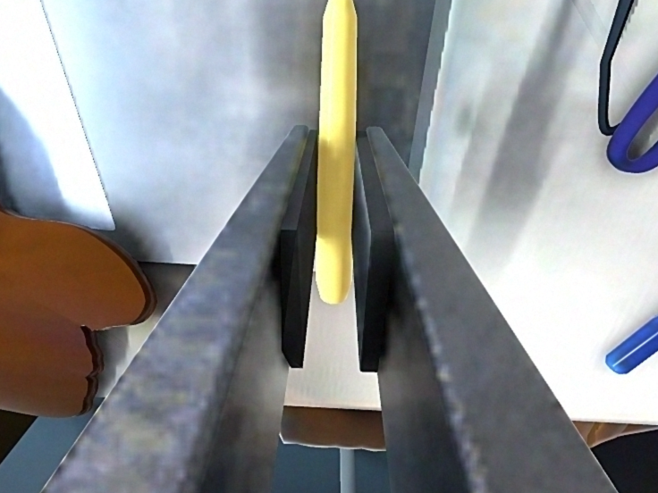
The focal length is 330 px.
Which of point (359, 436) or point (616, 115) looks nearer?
point (616, 115)

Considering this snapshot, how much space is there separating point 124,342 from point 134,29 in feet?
0.521

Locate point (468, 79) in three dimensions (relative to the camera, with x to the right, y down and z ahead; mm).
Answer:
(50, -60, 110)

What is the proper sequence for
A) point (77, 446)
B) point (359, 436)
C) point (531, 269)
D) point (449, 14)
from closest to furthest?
1. point (77, 446)
2. point (449, 14)
3. point (531, 269)
4. point (359, 436)

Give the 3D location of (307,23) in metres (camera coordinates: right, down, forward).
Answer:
(-0.007, -0.072, 0.099)

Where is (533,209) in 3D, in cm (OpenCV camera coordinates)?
(8.8, -1.7, 13.8)

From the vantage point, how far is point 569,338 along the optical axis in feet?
0.596

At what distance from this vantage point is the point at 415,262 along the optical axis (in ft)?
0.117

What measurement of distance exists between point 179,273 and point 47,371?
92 mm

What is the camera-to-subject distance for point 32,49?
10.5 cm

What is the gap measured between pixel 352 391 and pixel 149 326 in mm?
123

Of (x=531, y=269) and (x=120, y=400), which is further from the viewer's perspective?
(x=531, y=269)

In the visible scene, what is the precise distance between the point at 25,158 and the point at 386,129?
0.138 metres

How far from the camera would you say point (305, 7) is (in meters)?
0.096

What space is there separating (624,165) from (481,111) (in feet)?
0.191

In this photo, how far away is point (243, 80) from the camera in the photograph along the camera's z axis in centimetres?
10.9

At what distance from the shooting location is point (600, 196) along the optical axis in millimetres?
134

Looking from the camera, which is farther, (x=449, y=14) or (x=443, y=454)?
(x=449, y=14)

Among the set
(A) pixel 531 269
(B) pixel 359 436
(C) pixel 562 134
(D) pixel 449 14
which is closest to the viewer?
(D) pixel 449 14

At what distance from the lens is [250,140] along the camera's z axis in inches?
4.74

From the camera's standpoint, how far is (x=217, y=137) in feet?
0.394

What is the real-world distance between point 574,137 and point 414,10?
7.9 cm

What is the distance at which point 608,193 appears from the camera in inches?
5.25
